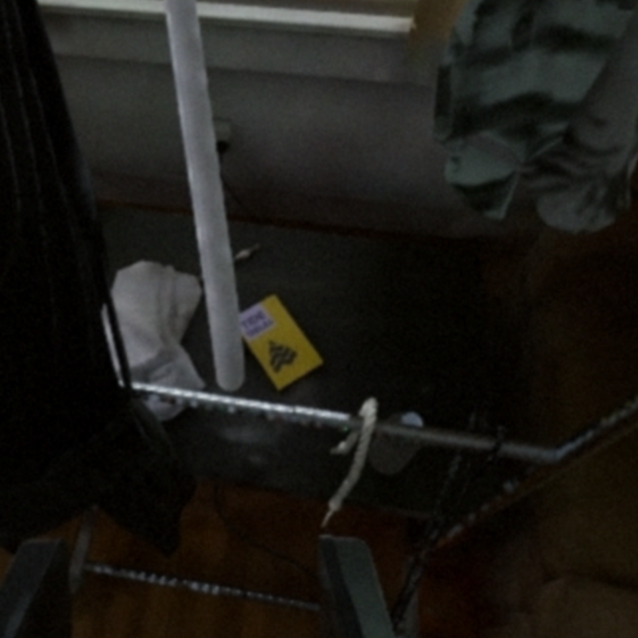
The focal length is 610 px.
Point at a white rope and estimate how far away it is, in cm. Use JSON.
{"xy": [363, 446], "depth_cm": 68.7}
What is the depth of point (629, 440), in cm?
108.6
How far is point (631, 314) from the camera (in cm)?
124.2
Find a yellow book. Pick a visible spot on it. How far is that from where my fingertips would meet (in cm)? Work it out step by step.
Where the fingertips would meet: pixel (193, 583), depth ~ 10.4 cm
Yellow book: pixel (262, 327), depth ~ 120.9 cm
Forward = object depth - fingertip depth = 120.9 - 10.4 = 110.5 cm
Right of the fingertips ~ 5.3 cm
Down from the fingertips ~ 12.4 cm
Total distance = sqrt(forward**2 + right**2 + down**2) = sqrt(110.5**2 + 5.3**2 + 12.4**2) = 111.3 cm
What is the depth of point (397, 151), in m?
1.65
